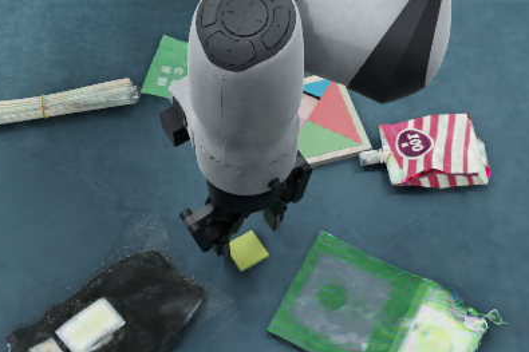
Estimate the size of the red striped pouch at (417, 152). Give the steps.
Physical size ≈ 12.6 cm
Edges: (379, 156), (484, 147)
Size in pixels = √((484 - 379)² + (156 - 147)²) = 105 px
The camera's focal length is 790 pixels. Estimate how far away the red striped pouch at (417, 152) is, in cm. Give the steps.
Depth = focal length · physical size / size in pixels = 790 · 12.6 / 105 = 94.8 cm
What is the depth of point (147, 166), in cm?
91.6
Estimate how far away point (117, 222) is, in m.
0.883
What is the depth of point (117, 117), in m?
0.950
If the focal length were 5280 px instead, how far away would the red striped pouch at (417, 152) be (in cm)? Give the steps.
Depth = focal length · physical size / size in pixels = 5280 · 12.6 / 105 = 633.6 cm
